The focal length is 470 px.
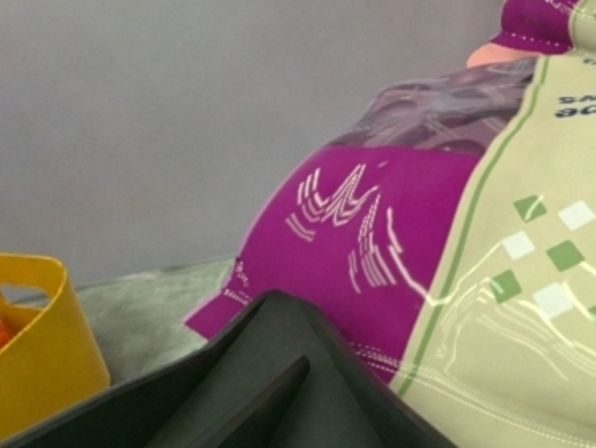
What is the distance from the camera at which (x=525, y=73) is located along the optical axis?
0.149 meters

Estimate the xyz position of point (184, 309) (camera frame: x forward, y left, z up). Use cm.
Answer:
(50.3, 11.0, -8.3)

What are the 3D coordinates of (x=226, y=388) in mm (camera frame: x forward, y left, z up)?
(98, 13, -32)

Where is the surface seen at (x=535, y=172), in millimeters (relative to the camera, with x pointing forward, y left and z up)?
(106, -57, 13)

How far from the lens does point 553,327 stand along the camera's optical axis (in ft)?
0.281

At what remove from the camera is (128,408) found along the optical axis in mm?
85

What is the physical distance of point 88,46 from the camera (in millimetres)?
468

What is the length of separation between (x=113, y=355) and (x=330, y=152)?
40.4 centimetres

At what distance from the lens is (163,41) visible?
0.461 meters

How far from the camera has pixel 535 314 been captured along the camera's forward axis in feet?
0.291

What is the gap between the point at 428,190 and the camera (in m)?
0.113

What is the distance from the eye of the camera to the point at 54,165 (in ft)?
1.779

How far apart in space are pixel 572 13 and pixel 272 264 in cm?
24.1

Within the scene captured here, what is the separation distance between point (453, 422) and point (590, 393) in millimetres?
25

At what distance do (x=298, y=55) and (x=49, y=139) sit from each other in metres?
0.282

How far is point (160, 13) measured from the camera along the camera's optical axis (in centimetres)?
44.7
